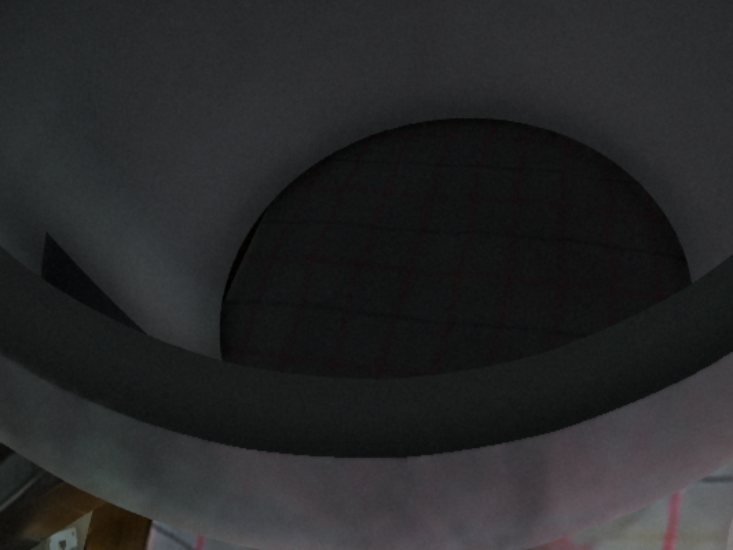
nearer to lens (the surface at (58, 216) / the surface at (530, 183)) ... the surface at (58, 216)
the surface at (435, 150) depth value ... 239 millimetres
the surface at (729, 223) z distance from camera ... 143 millimetres
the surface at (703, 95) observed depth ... 146 millimetres
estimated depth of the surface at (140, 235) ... 172 millimetres
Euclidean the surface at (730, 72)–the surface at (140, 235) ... 220 millimetres
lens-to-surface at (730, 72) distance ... 127 millimetres
